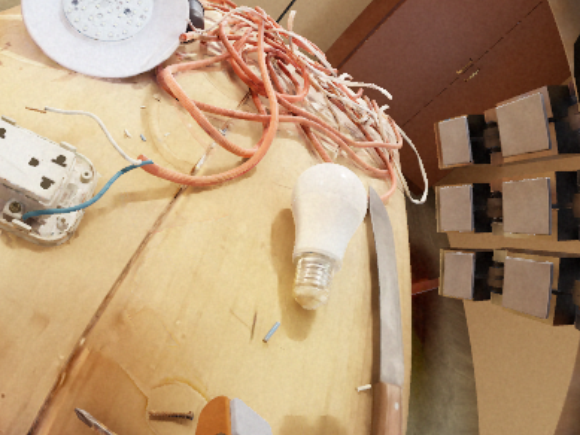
In terms of distance to the camera, which is greater: the white cord at pixel x=361, y=112 or the white round led lamp at pixel x=125, y=29?
white cord
Taking the white socket outlet at pixel x=0, y=152 as the reference, how far behind it is the spot at x=340, y=216 in depth, in centimetres? Leave out the unit.
10.9
Do you think the white light bulb at pixel x=318, y=215 or the spot at x=249, y=422 is closer to the camera?
spot at x=249, y=422
Based on this photo, what's the distance between the white socket outlet at pixel x=0, y=152 and the white light bulb at pixel x=318, y=215, in centimetres? Leave out the unit.
19.8
Depth ordering question: the spot at x=482, y=210 in front of the spot at x=91, y=48 relative to the camera? Answer yes or no.
yes
Compared with the spot at x=386, y=392, is the spot at x=565, y=298 farther from the camera? Answer yes or no.
no
So how far away from us is the spot at x=307, y=188 in this picture, in centimetres? Leave out the unit.
24.1
Measure the white cord at pixel x=361, y=112 to the white round led lamp at pixel x=125, y=29, straight line. Measure in centimetres. Leave out the unit.
30.8
